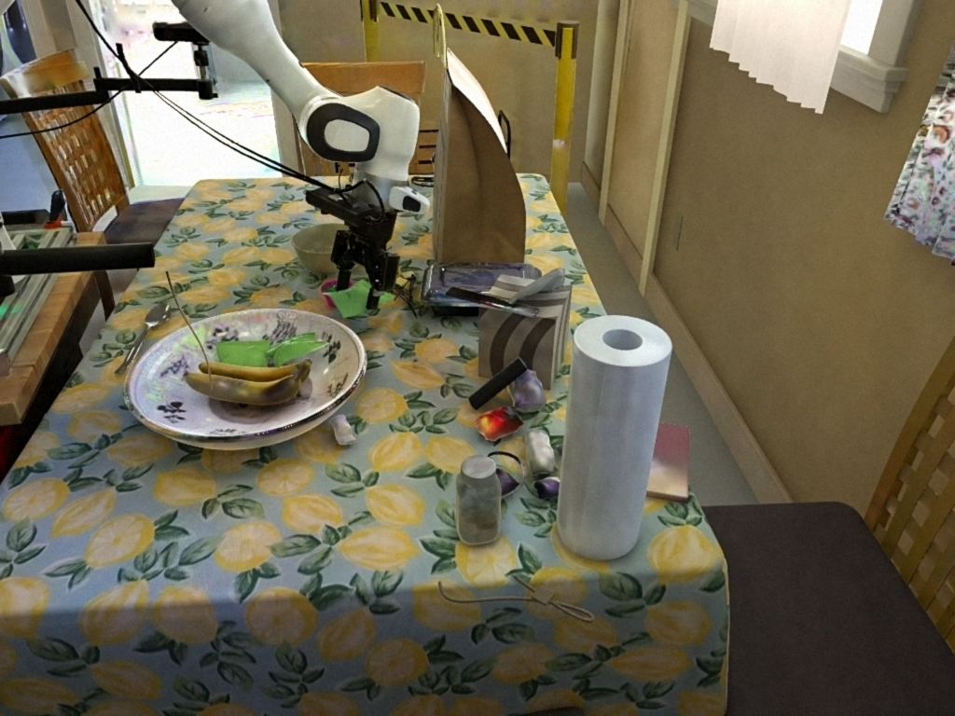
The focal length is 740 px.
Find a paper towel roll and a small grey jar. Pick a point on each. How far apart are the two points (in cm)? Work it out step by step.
Paper towel roll: pixel (603, 470), depth ≈ 79.9 cm
Small grey jar: pixel (478, 511), depth ≈ 86.0 cm
Offset across the image ≈ 14.6 cm
Depth offset = 86.0 - 79.9 = 6.1 cm
Total distance = √(offset across the image² + depth offset²) = √(14.6² + 6.1²) = 15.8 cm
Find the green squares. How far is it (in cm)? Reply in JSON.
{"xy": [353, 302], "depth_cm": 126.7}
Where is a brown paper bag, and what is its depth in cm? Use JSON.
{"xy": [473, 138], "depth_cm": 135.8}
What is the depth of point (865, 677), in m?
1.032
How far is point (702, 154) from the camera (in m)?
2.371
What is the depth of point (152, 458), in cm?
102.0
